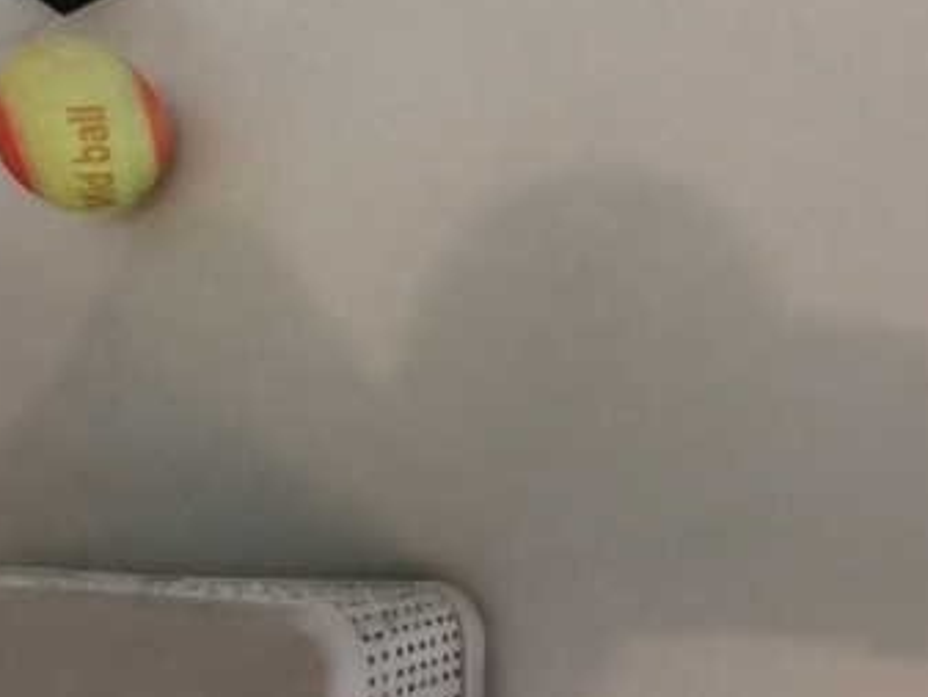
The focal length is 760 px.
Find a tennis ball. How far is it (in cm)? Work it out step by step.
Position in the image: (92, 133)
Endpoints: (19, 183), (134, 67)
Span in the image = √((134 - 19)² + (183 - 67)²) = 163 px
True span ≈ 6.3 cm
Depth = focal length × true span / span in the image = 760 × 6.3 / 163 = 29.4 cm
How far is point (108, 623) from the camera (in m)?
0.212
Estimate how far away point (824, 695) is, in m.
0.181
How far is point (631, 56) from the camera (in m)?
0.230
